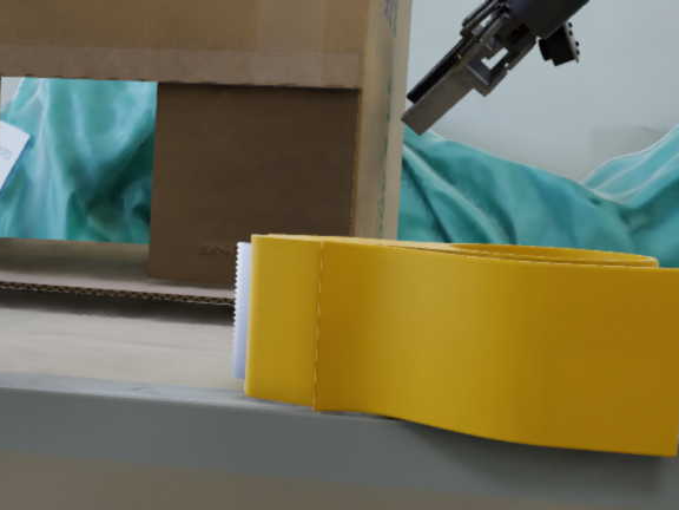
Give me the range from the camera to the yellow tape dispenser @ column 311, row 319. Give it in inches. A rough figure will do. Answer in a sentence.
The distance between the camera and the yellow tape dispenser @ column 311, row 319 comes out to 12 inches.
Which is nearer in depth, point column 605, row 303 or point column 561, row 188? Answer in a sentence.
Measured from the camera, the closer of point column 605, row 303 and point column 561, row 188 is point column 605, row 303.
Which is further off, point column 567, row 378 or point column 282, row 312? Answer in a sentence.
Given point column 567, row 378 and point column 282, row 312, the farther one from the lens is point column 282, row 312.
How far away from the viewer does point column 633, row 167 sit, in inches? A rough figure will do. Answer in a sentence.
Point column 633, row 167 is at a depth of 53 inches.
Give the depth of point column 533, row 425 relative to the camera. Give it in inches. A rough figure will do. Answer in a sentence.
The camera depth at point column 533, row 425 is 11 inches.
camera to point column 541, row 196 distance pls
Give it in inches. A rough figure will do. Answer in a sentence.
Point column 541, row 196 has a depth from the camera of 47 inches.
